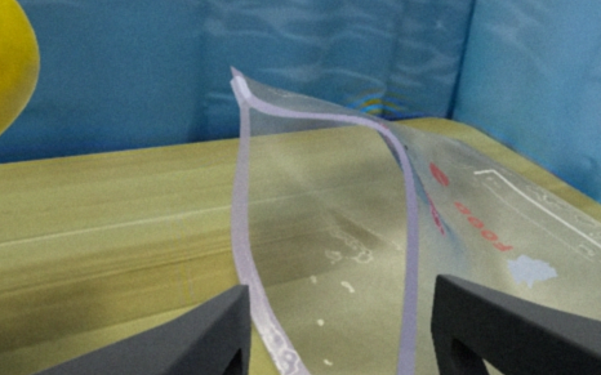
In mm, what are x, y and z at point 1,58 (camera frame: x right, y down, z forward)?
(-90, -39, 157)

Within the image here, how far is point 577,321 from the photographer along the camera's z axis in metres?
0.063

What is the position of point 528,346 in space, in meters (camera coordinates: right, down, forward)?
(0.029, 0.020, 0.063)

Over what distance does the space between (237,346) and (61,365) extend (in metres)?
0.040

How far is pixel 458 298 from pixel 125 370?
0.193 feet

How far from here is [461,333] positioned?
0.088 m

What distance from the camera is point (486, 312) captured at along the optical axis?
0.250 feet

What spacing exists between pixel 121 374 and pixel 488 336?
0.174ft

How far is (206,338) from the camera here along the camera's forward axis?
0.225 ft

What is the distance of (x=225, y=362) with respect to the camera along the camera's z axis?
0.263 ft

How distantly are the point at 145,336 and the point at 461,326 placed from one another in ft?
0.175

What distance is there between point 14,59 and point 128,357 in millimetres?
139

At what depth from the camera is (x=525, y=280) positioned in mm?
319

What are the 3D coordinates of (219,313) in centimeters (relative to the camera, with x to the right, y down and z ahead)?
(-1.3, 2.0, 7.9)

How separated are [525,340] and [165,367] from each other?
0.147 feet

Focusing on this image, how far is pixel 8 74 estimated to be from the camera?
160 millimetres

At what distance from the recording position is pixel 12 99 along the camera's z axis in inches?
6.52

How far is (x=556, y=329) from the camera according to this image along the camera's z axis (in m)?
0.059
